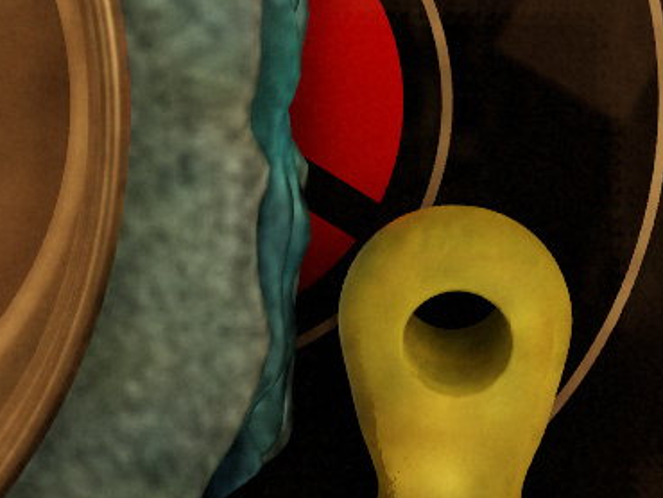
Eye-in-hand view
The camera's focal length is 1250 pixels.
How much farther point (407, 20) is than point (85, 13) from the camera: 3.2 centimeters.
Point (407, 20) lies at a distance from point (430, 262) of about 3.1 centimeters.
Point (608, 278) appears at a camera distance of 13.5 centimeters.
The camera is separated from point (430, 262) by 11.6 centimeters.
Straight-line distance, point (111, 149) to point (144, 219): 3.2 centimeters.
